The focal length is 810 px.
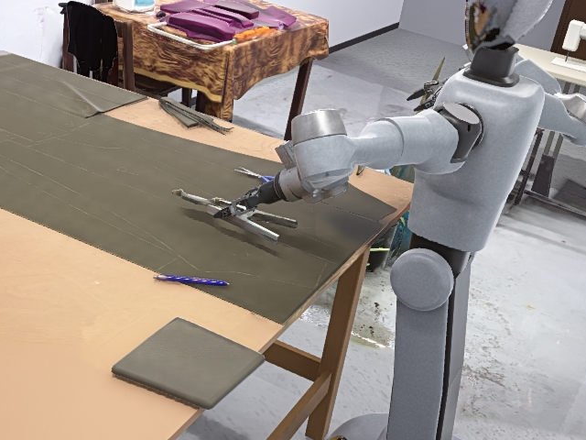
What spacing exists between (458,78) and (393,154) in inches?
14.28

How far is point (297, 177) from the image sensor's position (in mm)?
1704

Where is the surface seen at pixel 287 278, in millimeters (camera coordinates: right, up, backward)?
(-13, -124, -1716)

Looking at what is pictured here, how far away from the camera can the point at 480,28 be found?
1643 mm

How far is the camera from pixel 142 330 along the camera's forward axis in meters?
1.465

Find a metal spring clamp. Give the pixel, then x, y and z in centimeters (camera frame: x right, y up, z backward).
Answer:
[269,236], at (-5.1, -3.5, -177.5)

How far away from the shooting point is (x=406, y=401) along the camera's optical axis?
1967 mm

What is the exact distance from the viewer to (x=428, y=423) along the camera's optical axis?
196.1 centimetres

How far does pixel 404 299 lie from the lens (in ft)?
6.028

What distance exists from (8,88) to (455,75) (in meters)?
1.452

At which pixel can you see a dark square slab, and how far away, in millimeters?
(194, 354), 1393 millimeters

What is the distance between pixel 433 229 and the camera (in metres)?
1.799

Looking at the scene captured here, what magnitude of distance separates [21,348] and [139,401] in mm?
236

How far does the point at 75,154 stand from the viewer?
211.6 cm

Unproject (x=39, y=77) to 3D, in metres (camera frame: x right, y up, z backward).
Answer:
(-0.823, 0.463, -2.620)

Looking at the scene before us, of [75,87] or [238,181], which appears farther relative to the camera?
[75,87]

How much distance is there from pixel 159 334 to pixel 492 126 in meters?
0.769

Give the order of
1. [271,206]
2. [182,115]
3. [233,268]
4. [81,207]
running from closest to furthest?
[233,268] → [81,207] → [271,206] → [182,115]
